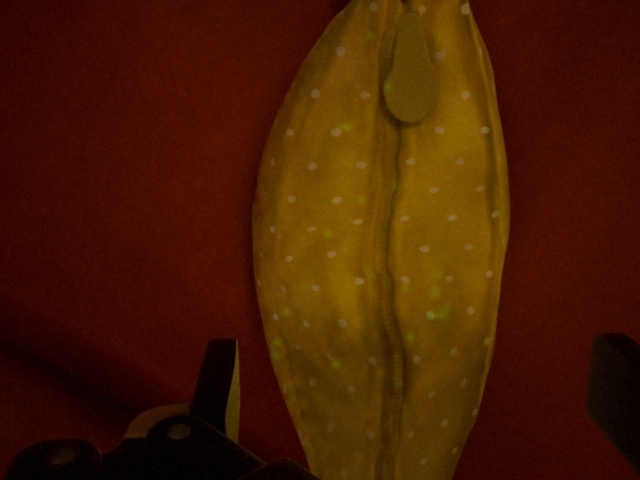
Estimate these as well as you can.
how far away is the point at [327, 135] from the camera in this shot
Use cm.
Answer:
18.0 cm.
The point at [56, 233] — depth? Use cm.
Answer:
24.6 cm.
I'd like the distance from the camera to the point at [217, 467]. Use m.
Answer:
0.101 m.
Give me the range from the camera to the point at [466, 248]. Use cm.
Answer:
19.9 cm.
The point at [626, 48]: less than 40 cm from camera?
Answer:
Yes.
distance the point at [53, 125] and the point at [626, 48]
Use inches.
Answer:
7.7 in.
